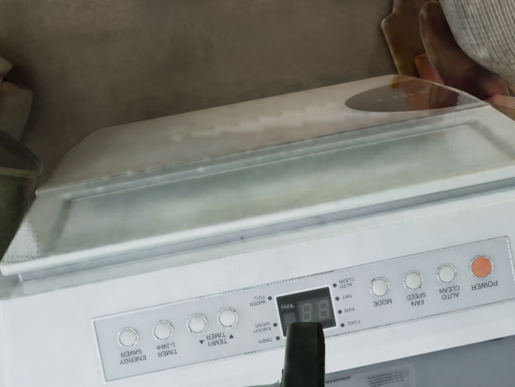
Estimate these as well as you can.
- is the gripper right of pixel column 483, row 183
True or false?
= false
- fingertips to pixel column 394, row 374, forward component along the gripper's pointing direction only? Report lengths in cm. Roughly is fine. Just the number.
= 36
- Say whether I should move up or down, in my camera's view, to point at pixel column 394, row 374.
= down
- Does the TCP fall short of pixel column 483, row 183 after 70 centimeters along its heading? True or false?
= false
